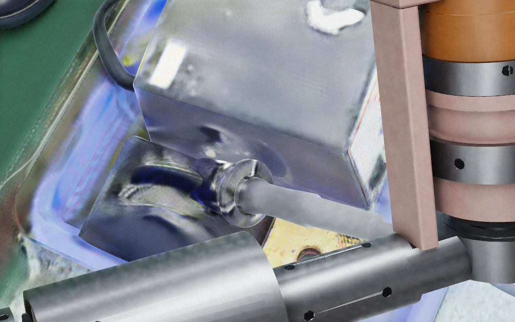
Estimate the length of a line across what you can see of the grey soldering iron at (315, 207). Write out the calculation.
Real size ≈ 2.0 cm
Edge pixels: (310, 227), (319, 196)
Apparent size = sqrt((319 - 310)^2 + (227 - 196)^2) = 32 px
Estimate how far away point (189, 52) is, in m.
0.71
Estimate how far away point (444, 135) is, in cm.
43.8
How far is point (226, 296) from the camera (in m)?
0.41
